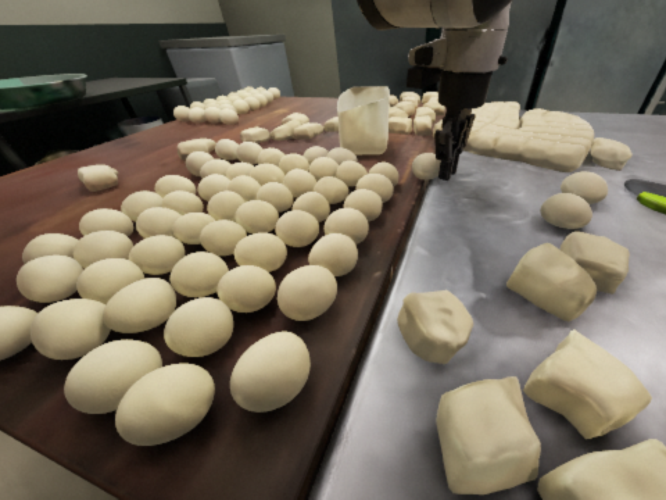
Next: the large scored cream dough slab at <552, 147> or the spot at pixel <498, 384>, which is closer to the camera?
spot at pixel <498, 384>
I want to know how far the spot at pixel <512, 461> is from the camera. Use mm. Digits only.
146
From the camera, how far is the dough ball at <260, 390>, in mm? Digits only.
203
